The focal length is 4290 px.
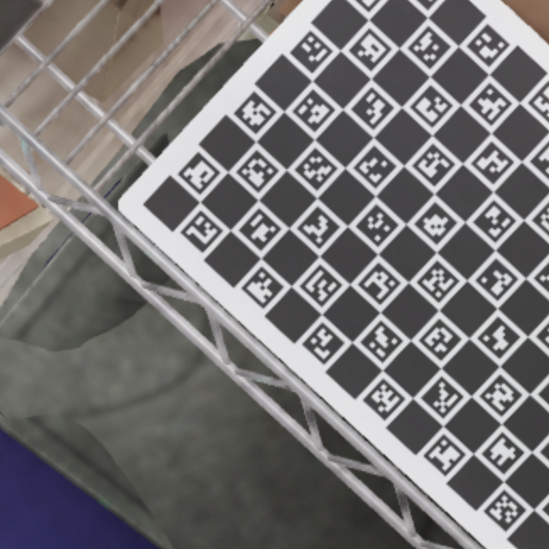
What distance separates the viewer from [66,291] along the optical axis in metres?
2.48

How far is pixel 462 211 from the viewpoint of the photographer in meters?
2.06

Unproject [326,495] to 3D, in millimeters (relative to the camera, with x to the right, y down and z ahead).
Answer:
(30, 125, 2424)

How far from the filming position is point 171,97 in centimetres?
254.1

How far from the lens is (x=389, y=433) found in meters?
2.08

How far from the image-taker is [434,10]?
2.05m

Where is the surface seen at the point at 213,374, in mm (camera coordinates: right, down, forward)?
(-35, 57, 2461)

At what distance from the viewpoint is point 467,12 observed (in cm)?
204.9

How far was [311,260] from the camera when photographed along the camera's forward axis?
207.0cm

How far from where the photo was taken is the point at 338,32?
6.738 feet

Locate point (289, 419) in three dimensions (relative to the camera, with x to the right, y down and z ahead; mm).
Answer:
(7, 71, 2102)

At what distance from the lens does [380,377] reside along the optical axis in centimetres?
207.7
